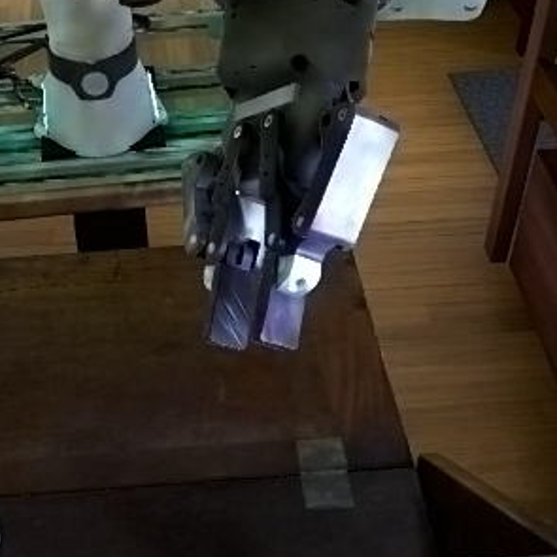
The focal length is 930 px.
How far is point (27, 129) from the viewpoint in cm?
128.3

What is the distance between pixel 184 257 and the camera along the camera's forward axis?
42.40 inches

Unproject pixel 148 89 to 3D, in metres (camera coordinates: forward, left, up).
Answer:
(1.237, 0.176, 0.256)

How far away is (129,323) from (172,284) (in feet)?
0.248

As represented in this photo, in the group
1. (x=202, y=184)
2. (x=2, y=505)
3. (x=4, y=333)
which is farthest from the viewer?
(x=4, y=333)

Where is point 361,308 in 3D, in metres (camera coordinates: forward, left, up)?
(1.018, -0.088, -0.031)

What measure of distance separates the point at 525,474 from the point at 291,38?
1.575 meters

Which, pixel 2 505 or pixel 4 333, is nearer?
pixel 2 505

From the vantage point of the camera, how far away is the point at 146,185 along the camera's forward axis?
1.256 metres

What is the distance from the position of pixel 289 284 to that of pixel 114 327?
2.017ft

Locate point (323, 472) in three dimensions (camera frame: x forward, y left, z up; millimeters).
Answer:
(859, -39, -173)

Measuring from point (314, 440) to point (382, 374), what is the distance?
10.9cm

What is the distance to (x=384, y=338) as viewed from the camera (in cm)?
207.9

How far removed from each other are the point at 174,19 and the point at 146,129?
0.334 m

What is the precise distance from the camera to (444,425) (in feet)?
6.295

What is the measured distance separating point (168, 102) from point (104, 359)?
1.854ft

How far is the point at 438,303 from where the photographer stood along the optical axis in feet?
7.095

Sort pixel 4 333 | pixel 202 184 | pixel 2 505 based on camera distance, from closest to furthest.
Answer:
1. pixel 202 184
2. pixel 2 505
3. pixel 4 333

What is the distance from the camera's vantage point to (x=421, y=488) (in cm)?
85.3

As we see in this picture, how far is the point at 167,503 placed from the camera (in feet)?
2.736

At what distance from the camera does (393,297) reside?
217.1cm
